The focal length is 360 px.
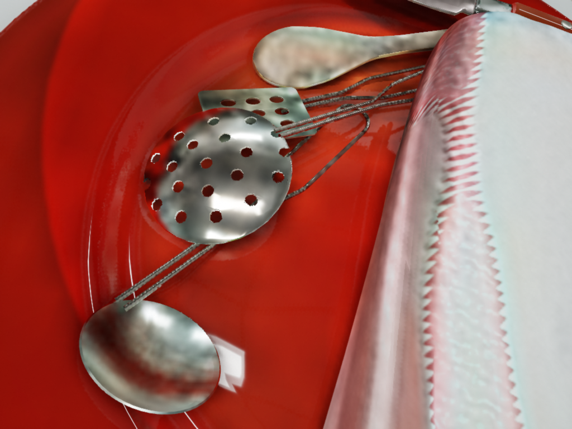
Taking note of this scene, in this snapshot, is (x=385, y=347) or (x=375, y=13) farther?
(x=375, y=13)

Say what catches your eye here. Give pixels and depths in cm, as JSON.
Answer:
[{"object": "steel turner", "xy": [298, 106], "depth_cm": 13.0}, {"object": "steel slotted spoon", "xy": [206, 230], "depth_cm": 9.9}, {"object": "steel ladle", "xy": [151, 340], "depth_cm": 9.1}]

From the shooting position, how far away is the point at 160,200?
0.111 metres

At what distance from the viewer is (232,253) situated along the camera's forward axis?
0.109 meters

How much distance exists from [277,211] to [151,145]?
4.6 centimetres

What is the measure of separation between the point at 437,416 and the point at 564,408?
0.027 meters

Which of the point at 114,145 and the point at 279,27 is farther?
the point at 279,27

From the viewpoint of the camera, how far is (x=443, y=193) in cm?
9.3

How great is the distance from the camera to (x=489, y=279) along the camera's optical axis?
0.086 meters

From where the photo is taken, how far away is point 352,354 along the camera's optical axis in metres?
0.093

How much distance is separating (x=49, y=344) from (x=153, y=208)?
45 millimetres

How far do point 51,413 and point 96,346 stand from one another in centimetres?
1.5

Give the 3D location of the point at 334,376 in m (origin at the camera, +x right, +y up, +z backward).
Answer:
(0.014, -0.046, -0.101)

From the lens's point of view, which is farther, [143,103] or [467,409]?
[143,103]

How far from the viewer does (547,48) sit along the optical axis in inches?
4.24

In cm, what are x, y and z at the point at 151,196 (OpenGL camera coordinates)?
(-4.0, 0.5, -10.5)

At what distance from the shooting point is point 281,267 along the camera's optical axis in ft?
0.360

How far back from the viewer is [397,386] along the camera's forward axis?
0.261 feet
